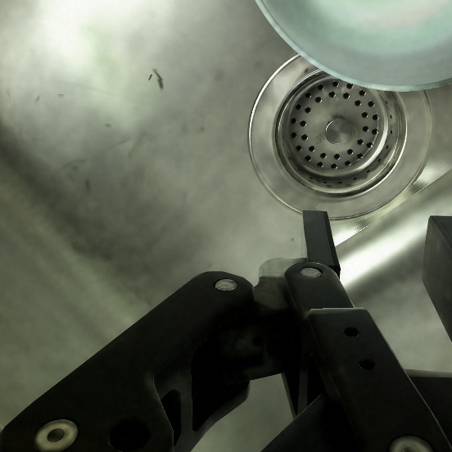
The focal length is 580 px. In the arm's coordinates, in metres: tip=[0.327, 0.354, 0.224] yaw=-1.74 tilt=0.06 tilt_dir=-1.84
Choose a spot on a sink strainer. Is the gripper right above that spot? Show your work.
Sink strainer: pixel (341, 116)
Spot straight below the gripper: (297, 97)
Gap right in the picture ~ 0.032 m
Gap up in the picture ~ -0.014 m
Picture right, in the arm's axes = (cos(yaw), sin(yaw)) = (cos(-1.74), sin(-1.74)) = (-0.168, -0.986)
Picture up, in the arm's axes = (-sin(yaw), cos(yaw)) = (0.986, -0.168)
Move = gap right * picture right + gap up * picture up = 0.032 * (-0.168, -0.986) + (-0.014) * (0.986, -0.168) = (-0.019, -0.029) m
New position = tip + move = (0.327, 0.354) + (-0.019, -0.029) = (0.308, 0.325) m
Distance to move = sqrt((-0.019)**2 + (-0.029)**2) = 0.035 m
Lined up (within 0.02 m)? 0.035 >= 0.02, so no
